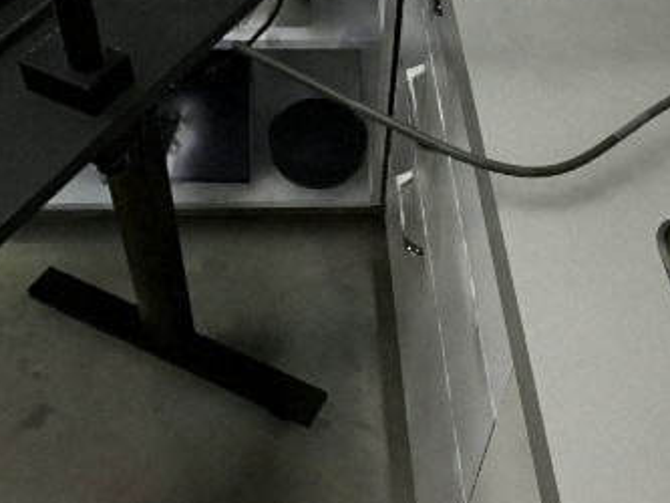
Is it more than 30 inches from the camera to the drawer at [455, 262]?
Yes
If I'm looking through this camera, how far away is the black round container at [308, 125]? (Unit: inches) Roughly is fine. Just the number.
69
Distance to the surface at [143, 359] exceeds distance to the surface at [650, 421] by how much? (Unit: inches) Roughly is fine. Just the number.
45
